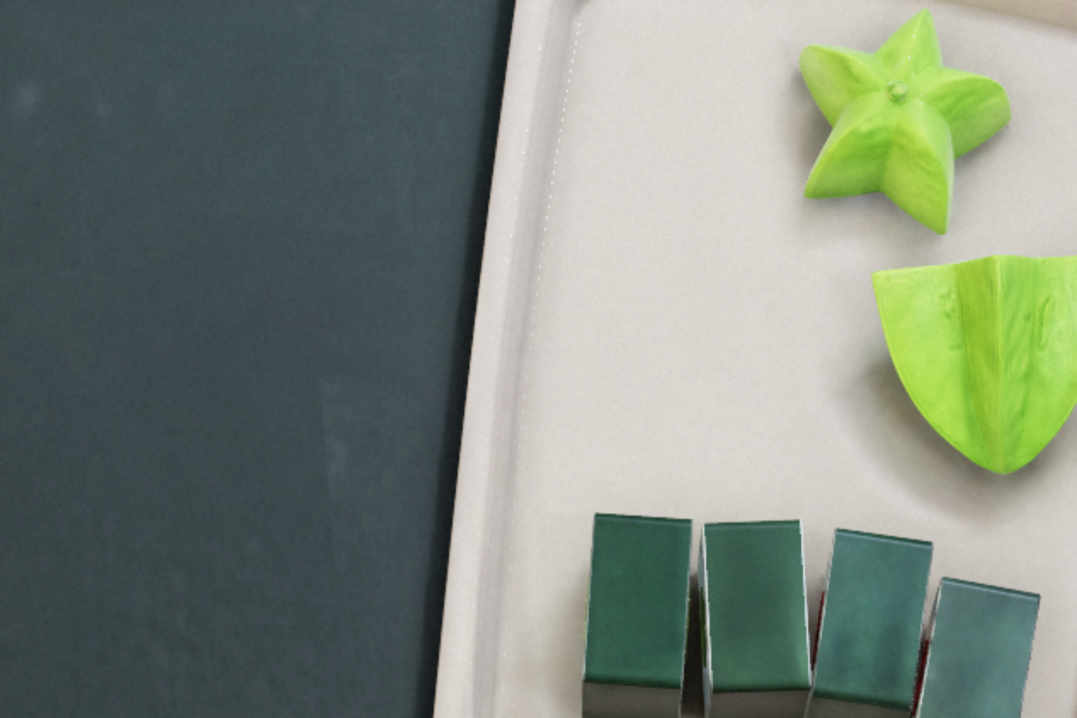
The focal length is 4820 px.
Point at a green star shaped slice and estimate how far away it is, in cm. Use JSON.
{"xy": [887, 106], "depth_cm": 105.1}
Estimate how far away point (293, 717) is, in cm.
105.0
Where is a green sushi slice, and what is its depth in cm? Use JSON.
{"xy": [890, 606], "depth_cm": 101.2}
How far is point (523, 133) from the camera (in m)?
1.071
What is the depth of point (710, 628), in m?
1.011
